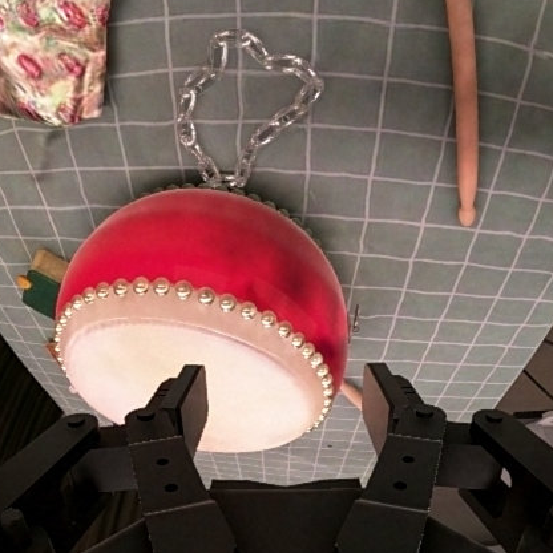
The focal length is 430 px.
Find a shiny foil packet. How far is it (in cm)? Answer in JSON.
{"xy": [59, 49], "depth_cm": 22.2}
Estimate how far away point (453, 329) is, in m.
0.423
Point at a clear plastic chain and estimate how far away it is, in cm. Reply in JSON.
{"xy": [275, 128], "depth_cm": 27.5}
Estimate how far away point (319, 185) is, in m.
0.316
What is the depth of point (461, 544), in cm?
6.0
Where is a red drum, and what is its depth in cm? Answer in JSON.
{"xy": [279, 338], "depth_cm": 25.8}
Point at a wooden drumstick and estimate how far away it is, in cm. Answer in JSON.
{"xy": [455, 12], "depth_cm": 19.7}
